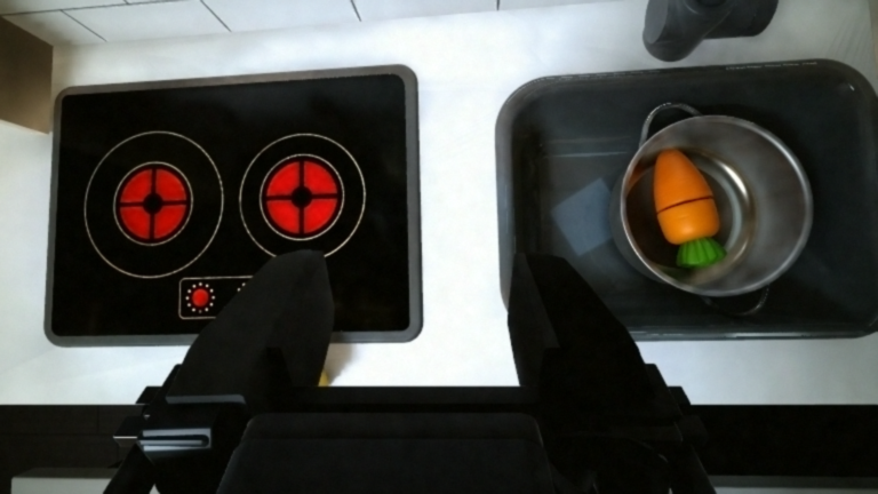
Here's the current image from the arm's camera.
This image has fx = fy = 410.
Measure how far the point at (344, 122) is from the gripper's fingertips. Round it. 9 in.
Robot, how far forward along the tool axis is the carrot at (670, 190) from your fingertips? Round it. 7 in.
How far is the carrot at (670, 190) laterally from where the fingertips are? Round it. Right by 7 in.
whats the distance to the point at (740, 304) from the gripper fingers
Round it. 12 in.
how far ahead of the gripper tips is the point at (330, 68) along its axis
Round it. 9 in.
